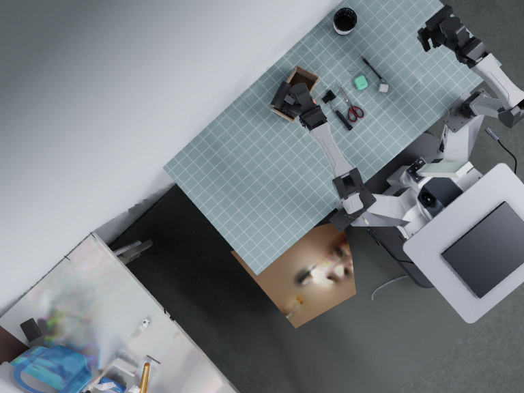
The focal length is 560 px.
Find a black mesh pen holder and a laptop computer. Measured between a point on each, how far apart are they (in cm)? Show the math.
Black mesh pen holder: pixel (342, 26), depth ≈ 222.3 cm
Laptop computer: pixel (473, 254), depth ≈ 216.3 cm
Difference across the image ≈ 103.6 cm
Depth difference = 222.3 − 216.3 = 6.0 cm
Distance = √(difference across the image² + depth difference²) = √(103.6² + 6.0²) = 103.8 cm
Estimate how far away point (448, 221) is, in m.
2.180
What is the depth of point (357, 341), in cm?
303.6
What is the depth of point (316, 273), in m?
2.546
